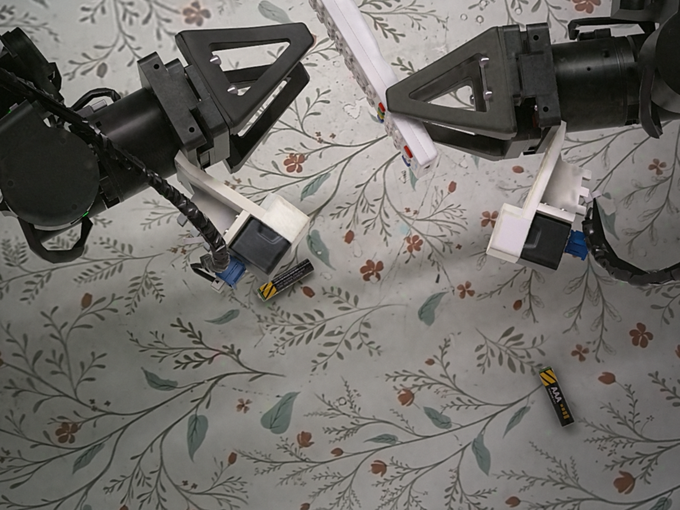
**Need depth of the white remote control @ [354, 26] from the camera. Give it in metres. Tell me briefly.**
The camera is 1.12 m from the white remote control @ [354, 26].

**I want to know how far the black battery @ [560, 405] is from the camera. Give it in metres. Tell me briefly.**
I'd say 1.27 m.

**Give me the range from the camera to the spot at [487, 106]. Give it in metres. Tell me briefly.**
Roughly 1.11 m from the viewpoint.

